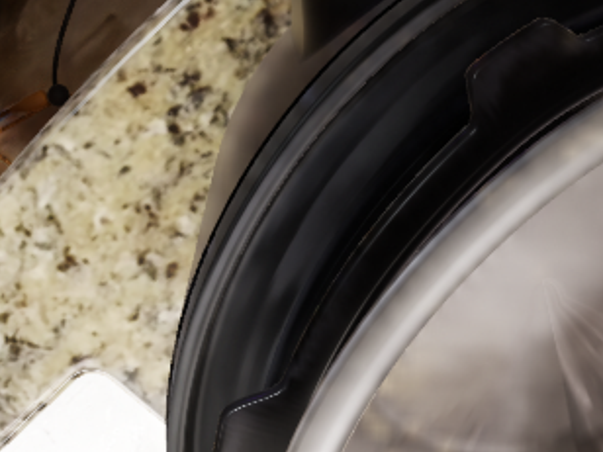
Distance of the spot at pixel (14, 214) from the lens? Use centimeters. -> 30.2
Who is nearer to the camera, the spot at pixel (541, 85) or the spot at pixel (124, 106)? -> spot at pixel (541, 85)
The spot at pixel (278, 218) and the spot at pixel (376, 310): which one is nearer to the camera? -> spot at pixel (376, 310)
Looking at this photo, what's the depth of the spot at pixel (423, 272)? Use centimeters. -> 9.1
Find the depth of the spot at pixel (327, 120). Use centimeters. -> 10.8
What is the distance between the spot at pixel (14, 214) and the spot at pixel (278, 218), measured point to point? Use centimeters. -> 22.3
